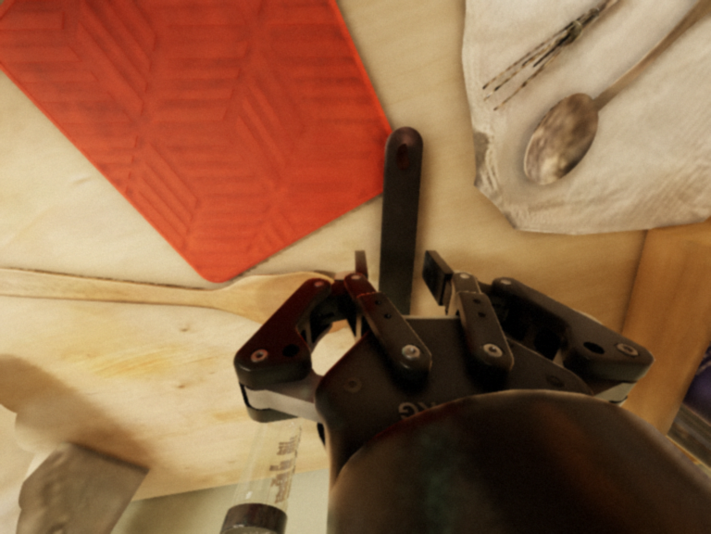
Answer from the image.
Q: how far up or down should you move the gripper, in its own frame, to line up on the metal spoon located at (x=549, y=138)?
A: 0.077m up
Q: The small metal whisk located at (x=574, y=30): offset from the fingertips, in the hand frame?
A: 0.093m right, 0.129m up, 0.018m forward
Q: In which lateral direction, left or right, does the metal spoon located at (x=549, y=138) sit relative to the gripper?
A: right
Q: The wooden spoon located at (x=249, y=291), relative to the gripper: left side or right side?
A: left
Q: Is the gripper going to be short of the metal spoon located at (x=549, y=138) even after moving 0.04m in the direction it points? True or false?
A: false
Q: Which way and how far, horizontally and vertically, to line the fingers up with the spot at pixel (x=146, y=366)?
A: 0.245m left, 0.135m down
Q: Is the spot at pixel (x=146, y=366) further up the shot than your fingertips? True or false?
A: false
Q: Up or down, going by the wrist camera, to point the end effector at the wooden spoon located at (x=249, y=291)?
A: down
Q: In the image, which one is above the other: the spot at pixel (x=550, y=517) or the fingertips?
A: the fingertips
